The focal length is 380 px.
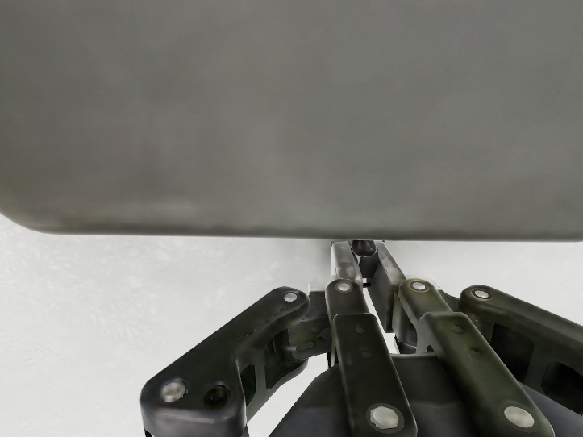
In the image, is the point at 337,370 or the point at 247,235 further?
the point at 247,235

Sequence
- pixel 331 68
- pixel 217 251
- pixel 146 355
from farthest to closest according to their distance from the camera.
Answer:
pixel 146 355
pixel 217 251
pixel 331 68

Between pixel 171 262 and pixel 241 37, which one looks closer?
pixel 241 37

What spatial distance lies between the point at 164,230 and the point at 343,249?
0.245 ft

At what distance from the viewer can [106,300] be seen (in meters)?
0.20

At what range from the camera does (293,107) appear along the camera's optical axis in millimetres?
107

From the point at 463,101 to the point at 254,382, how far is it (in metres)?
0.10

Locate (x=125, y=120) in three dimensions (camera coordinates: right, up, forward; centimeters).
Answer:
(-4.8, 2.8, 10.8)

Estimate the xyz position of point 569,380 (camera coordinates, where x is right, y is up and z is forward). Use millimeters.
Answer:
(81, -48, 109)

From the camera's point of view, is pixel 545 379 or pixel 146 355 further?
pixel 146 355

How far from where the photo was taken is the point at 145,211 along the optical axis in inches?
4.64

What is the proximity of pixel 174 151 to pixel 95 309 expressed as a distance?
5.06 inches

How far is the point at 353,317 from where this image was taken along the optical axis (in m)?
0.10

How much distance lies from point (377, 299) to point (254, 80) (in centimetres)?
9.7

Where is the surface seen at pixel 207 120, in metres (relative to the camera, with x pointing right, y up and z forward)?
(-0.024, 0.028, 0.108)

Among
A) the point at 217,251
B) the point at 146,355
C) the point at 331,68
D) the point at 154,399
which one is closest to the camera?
the point at 154,399

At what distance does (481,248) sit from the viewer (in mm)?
186

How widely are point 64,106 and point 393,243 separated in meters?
0.14

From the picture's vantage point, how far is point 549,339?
0.10 meters

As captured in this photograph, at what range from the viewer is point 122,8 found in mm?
98

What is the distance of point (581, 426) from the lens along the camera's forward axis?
7.7 cm

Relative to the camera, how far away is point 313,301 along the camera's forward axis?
0.422 feet

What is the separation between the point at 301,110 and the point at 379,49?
0.087 feet
